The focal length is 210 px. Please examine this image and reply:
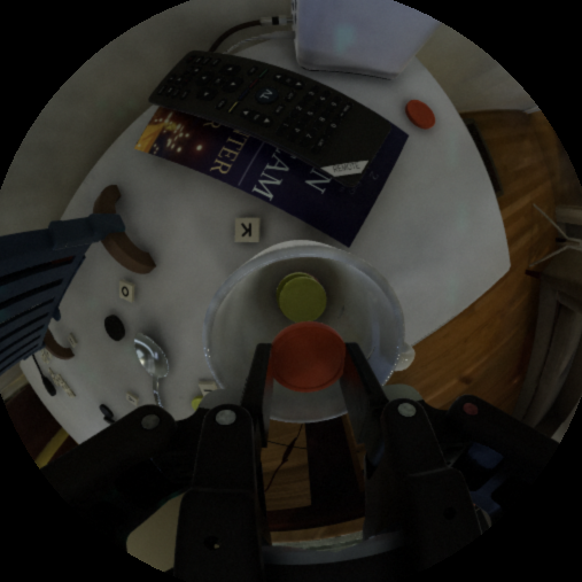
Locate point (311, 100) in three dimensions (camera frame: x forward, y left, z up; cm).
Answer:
(8.7, -1.2, 11.0)

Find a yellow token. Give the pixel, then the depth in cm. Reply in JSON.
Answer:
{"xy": [294, 296], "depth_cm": 14.6}

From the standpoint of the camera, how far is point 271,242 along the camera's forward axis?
0.165 meters

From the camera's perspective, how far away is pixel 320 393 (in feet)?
0.343

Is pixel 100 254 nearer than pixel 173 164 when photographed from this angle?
No

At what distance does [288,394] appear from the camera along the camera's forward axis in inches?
4.14

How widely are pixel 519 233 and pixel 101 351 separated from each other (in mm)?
1789

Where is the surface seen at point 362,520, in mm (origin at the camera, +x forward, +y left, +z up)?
(203, -127, -412)

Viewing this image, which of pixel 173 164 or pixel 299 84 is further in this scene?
pixel 173 164

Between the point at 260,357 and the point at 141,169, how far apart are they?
203 mm

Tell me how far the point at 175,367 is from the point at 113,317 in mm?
92

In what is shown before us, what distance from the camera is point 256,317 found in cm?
15.6

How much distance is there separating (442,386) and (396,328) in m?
1.401

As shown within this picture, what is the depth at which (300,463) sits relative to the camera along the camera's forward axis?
46.16 inches

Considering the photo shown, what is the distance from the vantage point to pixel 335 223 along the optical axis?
0.433 ft

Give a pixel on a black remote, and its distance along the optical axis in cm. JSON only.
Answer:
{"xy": [344, 140], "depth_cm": 9.5}

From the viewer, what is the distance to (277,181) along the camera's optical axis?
0.125m

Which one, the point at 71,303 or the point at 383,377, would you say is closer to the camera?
the point at 383,377

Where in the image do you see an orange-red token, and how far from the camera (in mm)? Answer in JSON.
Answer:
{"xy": [417, 109], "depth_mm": 121}

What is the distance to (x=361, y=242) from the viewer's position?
6.47 inches
